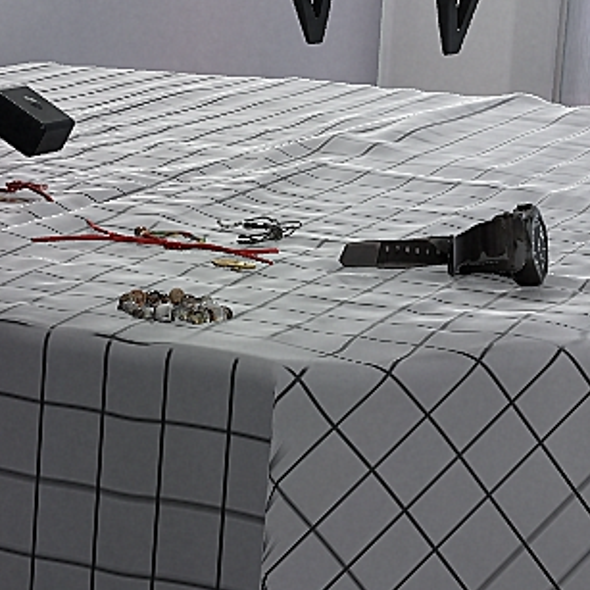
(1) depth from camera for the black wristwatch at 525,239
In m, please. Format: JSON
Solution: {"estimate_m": 1.76}
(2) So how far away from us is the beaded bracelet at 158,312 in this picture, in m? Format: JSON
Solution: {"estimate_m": 1.59}
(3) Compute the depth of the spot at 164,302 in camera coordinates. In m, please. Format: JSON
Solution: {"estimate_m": 1.64}
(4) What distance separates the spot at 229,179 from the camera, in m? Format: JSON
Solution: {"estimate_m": 2.13}
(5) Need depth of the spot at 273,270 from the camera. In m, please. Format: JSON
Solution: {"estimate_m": 1.78}
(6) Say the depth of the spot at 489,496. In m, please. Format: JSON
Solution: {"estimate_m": 1.60}
